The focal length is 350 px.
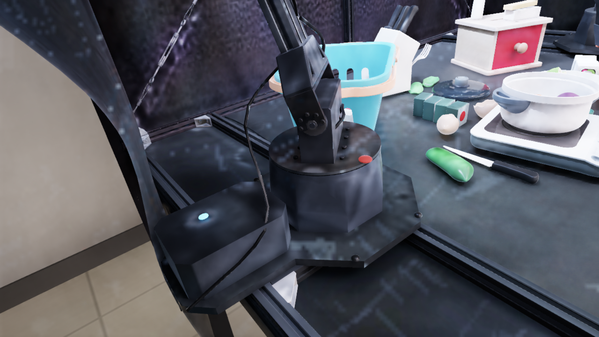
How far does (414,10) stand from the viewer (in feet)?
2.29

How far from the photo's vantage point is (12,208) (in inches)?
49.08

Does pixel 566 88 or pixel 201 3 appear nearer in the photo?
pixel 566 88

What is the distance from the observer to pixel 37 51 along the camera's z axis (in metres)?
0.23

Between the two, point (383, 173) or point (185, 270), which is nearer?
point (185, 270)

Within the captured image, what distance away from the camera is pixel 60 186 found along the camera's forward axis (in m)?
1.31

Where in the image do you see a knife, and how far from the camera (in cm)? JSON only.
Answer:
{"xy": [530, 179], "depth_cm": 44.1}

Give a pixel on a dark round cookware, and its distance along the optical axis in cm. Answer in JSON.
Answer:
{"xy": [463, 91], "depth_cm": 70.9}

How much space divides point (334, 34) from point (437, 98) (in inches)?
15.30

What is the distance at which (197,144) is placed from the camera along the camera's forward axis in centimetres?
65.9

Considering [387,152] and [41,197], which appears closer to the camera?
[387,152]

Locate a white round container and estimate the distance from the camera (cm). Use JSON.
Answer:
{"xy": [514, 97], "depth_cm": 48.3}

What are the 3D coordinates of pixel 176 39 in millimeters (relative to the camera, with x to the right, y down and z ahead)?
(-230, -241, 648)

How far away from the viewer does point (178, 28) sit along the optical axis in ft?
2.19

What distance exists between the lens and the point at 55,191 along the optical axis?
131.1 centimetres

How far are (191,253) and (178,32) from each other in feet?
1.64

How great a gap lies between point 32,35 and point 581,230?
0.53 metres

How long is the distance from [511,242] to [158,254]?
36.8 cm

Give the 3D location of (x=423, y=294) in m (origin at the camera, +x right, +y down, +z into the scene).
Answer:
(0.115, 0.117, 0.323)

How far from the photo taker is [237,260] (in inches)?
12.33
